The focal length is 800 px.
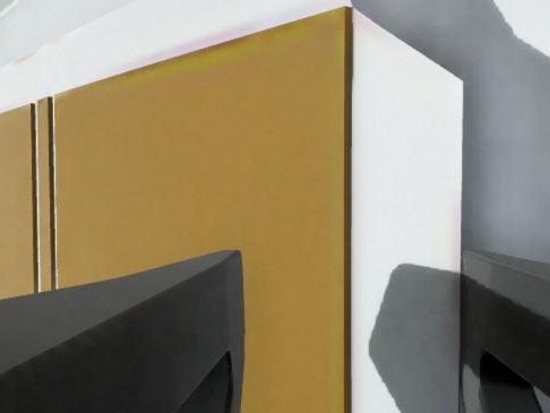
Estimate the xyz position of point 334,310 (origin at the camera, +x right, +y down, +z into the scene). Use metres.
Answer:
(0.008, 0.015, 0.114)

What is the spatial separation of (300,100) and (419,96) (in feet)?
0.075

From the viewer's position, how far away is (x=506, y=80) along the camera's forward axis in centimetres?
12.2

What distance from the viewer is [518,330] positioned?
0.072 m

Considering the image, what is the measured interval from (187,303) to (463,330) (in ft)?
0.147

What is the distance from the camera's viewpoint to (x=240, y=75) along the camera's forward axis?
0.439ft

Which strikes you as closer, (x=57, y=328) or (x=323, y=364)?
(x=57, y=328)

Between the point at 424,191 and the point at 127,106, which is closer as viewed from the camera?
the point at 424,191

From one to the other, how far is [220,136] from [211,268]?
0.066 metres

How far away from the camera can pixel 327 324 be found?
0.377 feet

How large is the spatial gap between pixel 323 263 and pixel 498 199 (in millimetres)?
30

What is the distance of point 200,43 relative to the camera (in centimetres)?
14.8

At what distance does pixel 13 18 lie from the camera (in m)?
0.276

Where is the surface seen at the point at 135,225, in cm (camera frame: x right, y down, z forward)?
(-2.9, 0.4, 16.8)

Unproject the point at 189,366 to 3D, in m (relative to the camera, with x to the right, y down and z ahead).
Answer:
(-0.007, 0.013, 0.066)

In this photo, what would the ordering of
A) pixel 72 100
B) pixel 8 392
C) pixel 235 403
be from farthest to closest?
pixel 72 100 → pixel 235 403 → pixel 8 392

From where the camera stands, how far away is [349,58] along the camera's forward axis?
11.2cm

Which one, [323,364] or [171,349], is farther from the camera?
[323,364]

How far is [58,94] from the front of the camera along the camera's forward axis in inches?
8.09

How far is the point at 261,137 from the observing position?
0.422 ft

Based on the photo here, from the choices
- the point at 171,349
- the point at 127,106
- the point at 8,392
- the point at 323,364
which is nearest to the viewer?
the point at 8,392

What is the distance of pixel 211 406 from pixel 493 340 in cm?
3.1

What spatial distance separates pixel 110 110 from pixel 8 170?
0.083 meters
